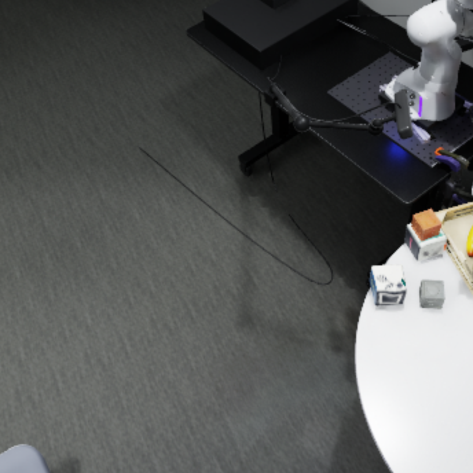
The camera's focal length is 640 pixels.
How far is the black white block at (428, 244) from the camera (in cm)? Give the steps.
Physical size ~ 10.7 cm
Opposite edges: (404, 241), (445, 246)
Size in the image = sqrt((445 - 404)**2 + (246 - 241)**2) = 41 px
Distance from the camera = focal length * physical size / size in the image = 640 * 10.7 / 41 = 167.0 cm
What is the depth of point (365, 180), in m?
2.886
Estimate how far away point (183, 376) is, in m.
2.411
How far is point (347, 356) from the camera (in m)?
2.381
